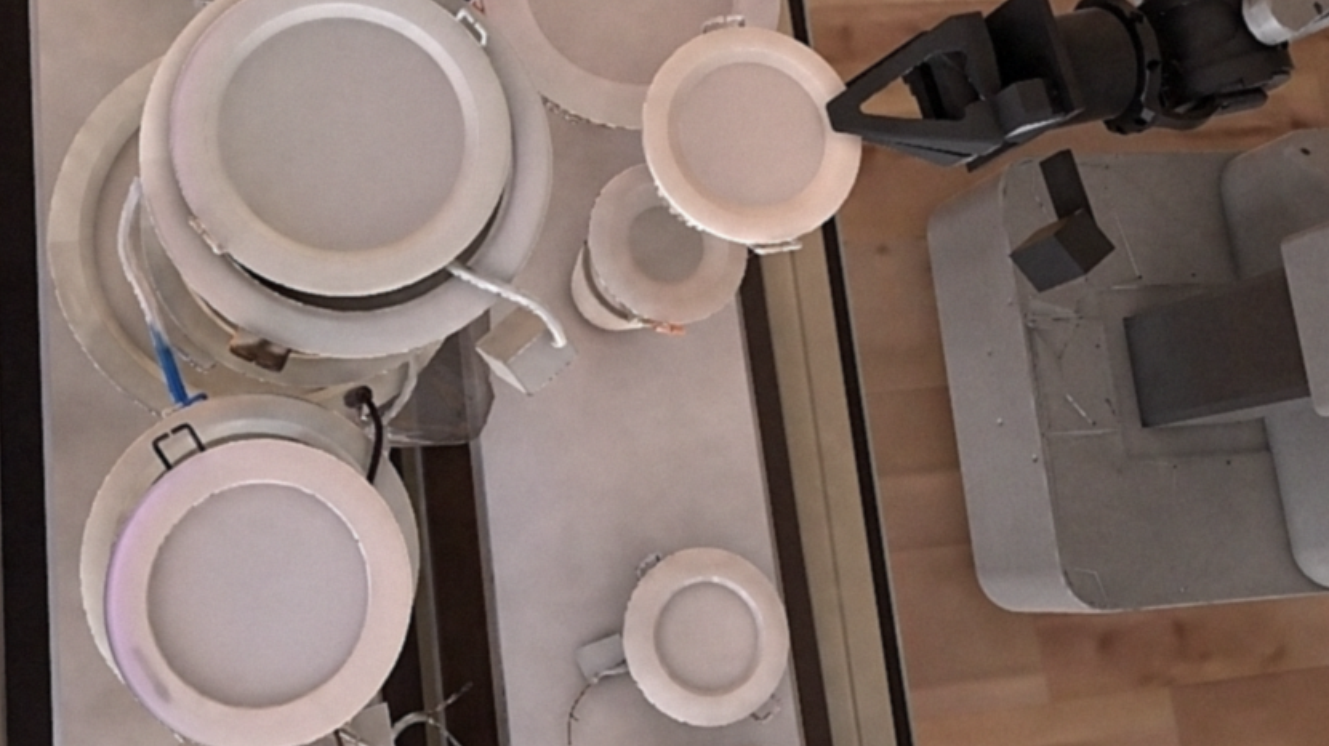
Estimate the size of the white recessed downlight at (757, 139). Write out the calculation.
Real span ≈ 10.7 cm
Opposite edges: (650, 86), (851, 187)
Apparent span = √((851 - 650)² + (187 - 86)²) = 225 px
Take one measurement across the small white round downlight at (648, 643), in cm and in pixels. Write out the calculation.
Real span ≈ 12.3 cm
Opposite edges: (573, 652), (787, 628)
Apparent span = √((787 - 573)² + (652 - 628)²) = 215 px
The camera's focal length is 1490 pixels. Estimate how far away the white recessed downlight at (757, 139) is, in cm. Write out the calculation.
Depth = focal length · real span / apparent span = 1490 · 10.7 / 225 = 70.9 cm
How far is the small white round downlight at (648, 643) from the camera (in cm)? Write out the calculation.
Depth = focal length · real span / apparent span = 1490 · 12.3 / 215 = 85.2 cm
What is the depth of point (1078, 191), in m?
0.724
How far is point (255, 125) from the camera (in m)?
0.622
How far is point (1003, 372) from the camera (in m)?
1.663
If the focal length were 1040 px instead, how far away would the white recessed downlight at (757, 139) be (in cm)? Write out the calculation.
Depth = focal length · real span / apparent span = 1040 · 10.7 / 225 = 49.5 cm
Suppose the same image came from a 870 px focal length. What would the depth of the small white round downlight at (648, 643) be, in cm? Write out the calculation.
Depth = focal length · real span / apparent span = 870 · 12.3 / 215 = 49.8 cm
